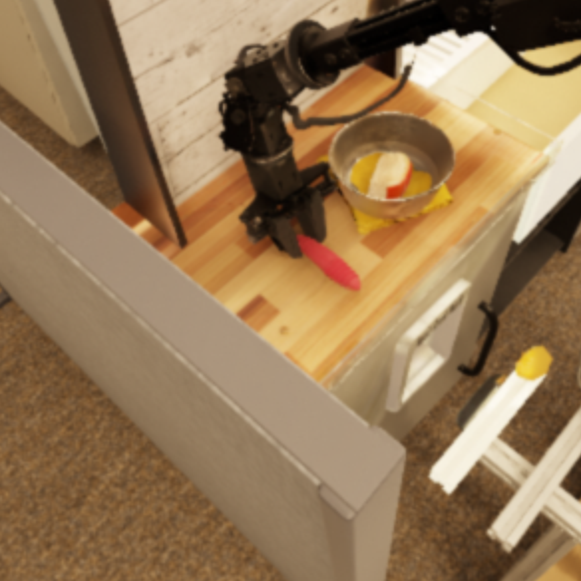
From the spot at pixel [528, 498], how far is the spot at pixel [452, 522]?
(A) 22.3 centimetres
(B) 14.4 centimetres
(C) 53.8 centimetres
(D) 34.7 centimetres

(C)

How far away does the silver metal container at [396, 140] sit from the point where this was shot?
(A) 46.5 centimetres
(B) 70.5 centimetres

(B)

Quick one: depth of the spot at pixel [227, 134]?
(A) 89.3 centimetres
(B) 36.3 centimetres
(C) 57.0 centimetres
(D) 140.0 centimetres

(C)

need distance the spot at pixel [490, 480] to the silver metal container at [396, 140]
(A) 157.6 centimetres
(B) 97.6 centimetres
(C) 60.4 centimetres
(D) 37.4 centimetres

(C)

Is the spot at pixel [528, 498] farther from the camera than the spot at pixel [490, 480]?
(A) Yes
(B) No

(B)

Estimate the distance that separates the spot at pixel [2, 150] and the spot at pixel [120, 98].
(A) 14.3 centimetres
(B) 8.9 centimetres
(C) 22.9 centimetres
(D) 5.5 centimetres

(A)

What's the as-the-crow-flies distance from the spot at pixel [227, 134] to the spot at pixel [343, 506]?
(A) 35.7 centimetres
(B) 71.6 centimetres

(A)

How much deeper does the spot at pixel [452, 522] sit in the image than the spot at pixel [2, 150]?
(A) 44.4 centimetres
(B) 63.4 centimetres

(B)

